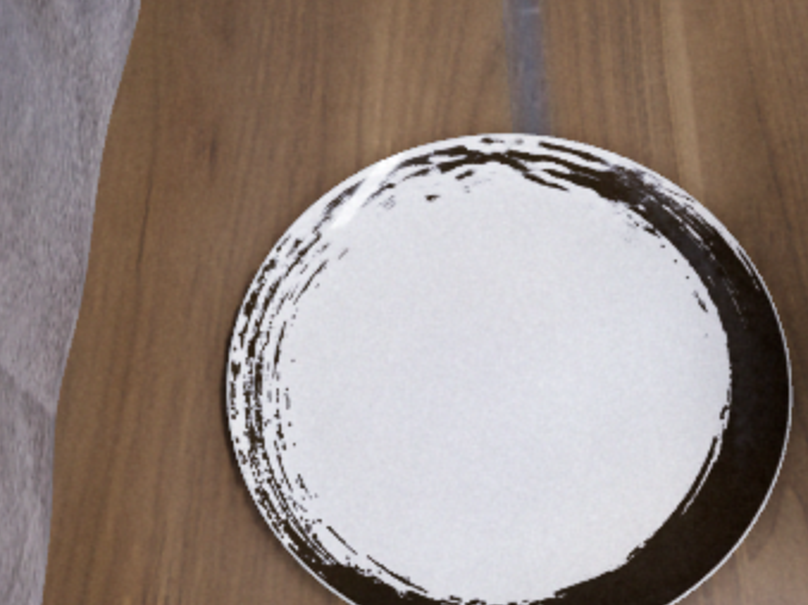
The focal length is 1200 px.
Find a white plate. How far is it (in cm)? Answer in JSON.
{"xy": [425, 470], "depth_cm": 54.9}
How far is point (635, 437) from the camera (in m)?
0.551
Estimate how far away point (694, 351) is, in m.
0.569
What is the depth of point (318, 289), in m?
0.594
